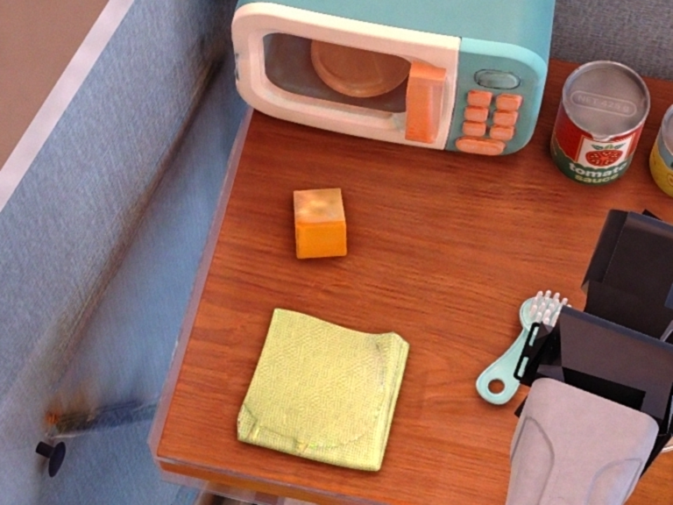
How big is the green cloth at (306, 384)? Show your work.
True size ≈ 10.6 cm
Edge pixels: (255, 372), (395, 405)
Size in the image = √((395 - 255)² + (405 - 372)²) = 144 px
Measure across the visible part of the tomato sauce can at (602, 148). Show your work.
True size ≈ 6.4 cm
Edge pixels: (552, 135), (632, 156)
Size in the image = √((632 - 552)² + (156 - 135)²) = 83 px
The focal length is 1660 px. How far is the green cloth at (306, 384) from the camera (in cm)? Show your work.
Depth = focal length × true size / size in the image = 1660 × 10.6 / 144 = 122.2 cm
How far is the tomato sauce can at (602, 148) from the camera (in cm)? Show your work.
Depth = focal length × true size / size in the image = 1660 × 6.4 / 83 = 128.0 cm
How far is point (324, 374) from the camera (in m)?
1.231
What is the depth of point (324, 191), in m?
1.298
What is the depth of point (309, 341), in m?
1.242
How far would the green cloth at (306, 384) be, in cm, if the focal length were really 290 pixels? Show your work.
Depth = focal length × true size / size in the image = 290 × 10.6 / 144 = 21.3 cm
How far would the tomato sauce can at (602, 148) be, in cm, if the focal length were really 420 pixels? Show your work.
Depth = focal length × true size / size in the image = 420 × 6.4 / 83 = 32.4 cm
